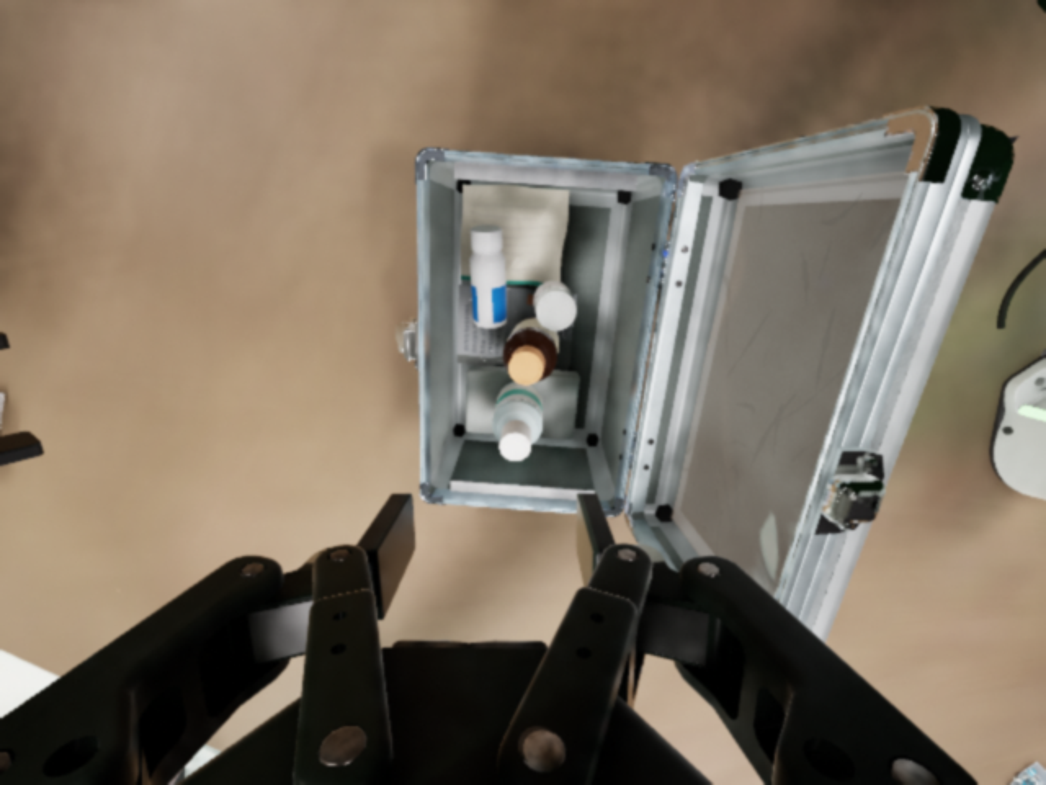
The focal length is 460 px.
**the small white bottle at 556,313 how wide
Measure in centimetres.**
Approx. 3.2 centimetres

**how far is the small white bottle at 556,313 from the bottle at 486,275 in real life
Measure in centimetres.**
Approx. 6.4 centimetres

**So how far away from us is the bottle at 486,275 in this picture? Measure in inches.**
Approx. 14.4 inches

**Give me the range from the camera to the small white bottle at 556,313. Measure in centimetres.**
Approx. 36.6 centimetres

